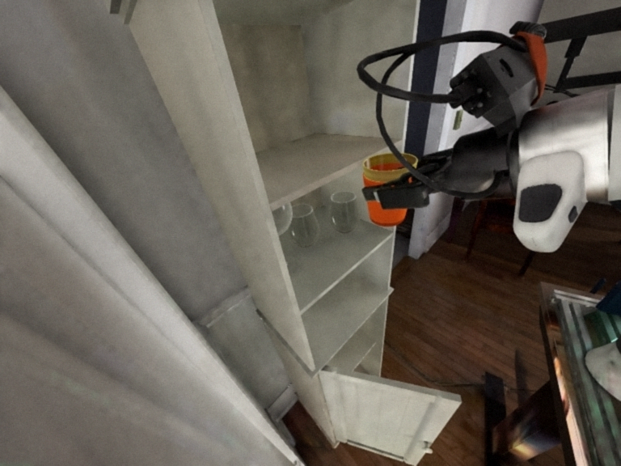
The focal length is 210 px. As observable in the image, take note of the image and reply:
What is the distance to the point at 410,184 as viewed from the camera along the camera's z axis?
0.245 meters

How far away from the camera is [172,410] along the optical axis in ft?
0.560

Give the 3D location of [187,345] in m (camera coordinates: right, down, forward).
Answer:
(-0.181, 0.166, 0.318)

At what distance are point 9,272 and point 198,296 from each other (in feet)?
1.891

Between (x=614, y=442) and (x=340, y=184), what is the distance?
0.788 meters

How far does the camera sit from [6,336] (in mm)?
83

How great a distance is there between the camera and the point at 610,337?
0.551 meters

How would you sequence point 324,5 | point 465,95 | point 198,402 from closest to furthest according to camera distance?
point 465,95 < point 198,402 < point 324,5

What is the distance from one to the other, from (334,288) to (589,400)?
62.8 cm

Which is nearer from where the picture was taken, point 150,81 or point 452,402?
point 150,81

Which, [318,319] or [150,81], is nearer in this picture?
[150,81]

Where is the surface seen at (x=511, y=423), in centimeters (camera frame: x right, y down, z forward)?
(75.0, 71.0, 80.1)

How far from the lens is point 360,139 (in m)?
0.510

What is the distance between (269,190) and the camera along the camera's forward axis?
33.3cm

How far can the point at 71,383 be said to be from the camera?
95mm

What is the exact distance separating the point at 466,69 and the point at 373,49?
35.6 cm

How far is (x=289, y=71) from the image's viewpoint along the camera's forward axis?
532mm
